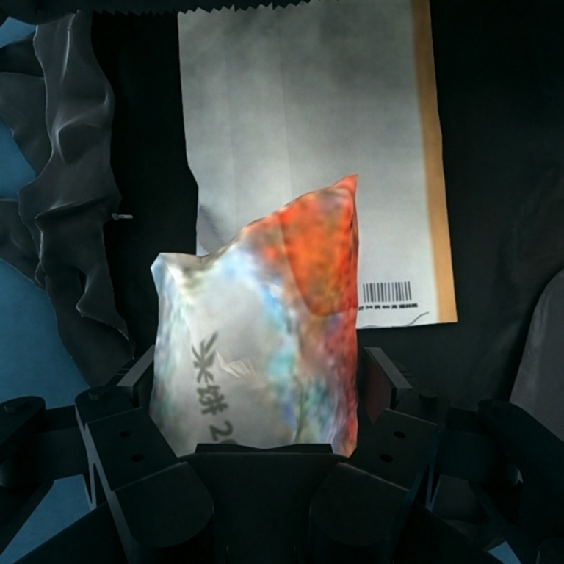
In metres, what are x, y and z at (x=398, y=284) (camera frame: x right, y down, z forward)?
(0.067, 0.001, 0.207)

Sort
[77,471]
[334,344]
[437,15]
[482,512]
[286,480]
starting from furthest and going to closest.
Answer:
1. [437,15]
2. [482,512]
3. [334,344]
4. [77,471]
5. [286,480]

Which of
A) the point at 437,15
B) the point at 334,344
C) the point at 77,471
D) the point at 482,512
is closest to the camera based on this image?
the point at 77,471

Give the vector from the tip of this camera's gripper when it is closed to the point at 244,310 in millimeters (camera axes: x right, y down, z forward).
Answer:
(-5, -26, -44)

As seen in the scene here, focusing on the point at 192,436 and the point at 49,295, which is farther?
the point at 49,295

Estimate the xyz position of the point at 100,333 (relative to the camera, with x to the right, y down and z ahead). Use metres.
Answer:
(-0.115, 0.032, 0.230)

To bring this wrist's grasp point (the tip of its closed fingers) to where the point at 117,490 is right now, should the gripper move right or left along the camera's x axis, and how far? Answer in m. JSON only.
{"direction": "left", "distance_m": 0.020}

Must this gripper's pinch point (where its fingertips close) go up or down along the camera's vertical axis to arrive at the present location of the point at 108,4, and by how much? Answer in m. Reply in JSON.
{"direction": "up", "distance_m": 0.120}

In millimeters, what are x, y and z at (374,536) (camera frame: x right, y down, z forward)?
(13, 35, 50)

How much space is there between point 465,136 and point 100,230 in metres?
0.226

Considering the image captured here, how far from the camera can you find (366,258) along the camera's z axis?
21.1 cm

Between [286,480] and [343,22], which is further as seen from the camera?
[343,22]

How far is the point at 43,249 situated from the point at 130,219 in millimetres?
53

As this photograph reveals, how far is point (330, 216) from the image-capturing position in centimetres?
11.8

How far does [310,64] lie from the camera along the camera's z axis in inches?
8.51

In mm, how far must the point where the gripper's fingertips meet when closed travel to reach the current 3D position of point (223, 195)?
115

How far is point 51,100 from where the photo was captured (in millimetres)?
226

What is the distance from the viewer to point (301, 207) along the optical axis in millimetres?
118

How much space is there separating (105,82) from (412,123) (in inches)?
7.04

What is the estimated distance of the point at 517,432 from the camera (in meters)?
0.087

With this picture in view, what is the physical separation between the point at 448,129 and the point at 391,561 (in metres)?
0.226

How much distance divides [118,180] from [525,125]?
0.827 ft

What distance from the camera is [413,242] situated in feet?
0.675

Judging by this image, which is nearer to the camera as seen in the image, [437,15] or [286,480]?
[286,480]

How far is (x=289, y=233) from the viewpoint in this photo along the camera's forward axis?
116 millimetres

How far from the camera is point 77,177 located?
8.53 inches

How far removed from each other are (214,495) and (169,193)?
202 millimetres
